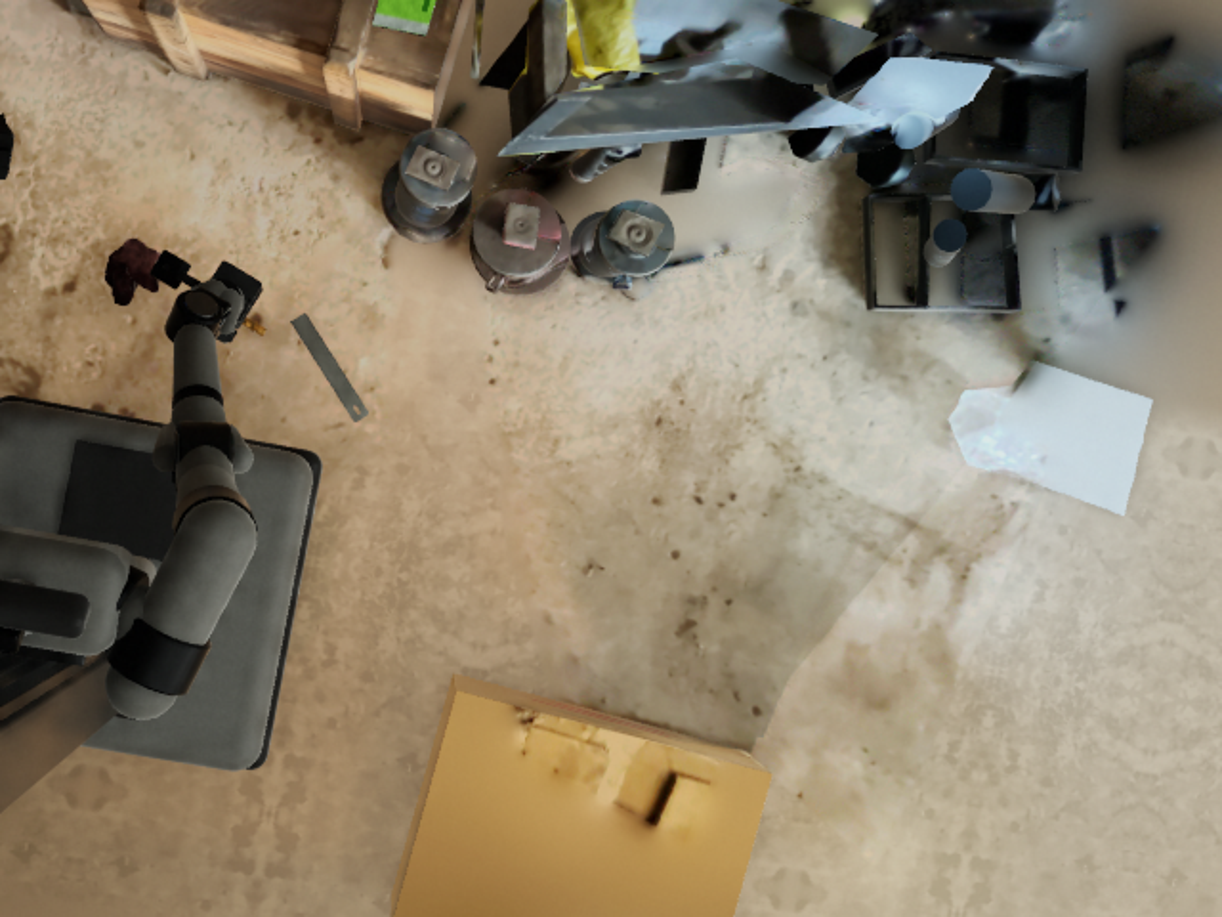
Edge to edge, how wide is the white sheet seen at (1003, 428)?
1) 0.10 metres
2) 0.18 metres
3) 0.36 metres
2)
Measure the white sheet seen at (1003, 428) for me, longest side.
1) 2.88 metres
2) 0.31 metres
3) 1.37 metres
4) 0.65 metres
2)
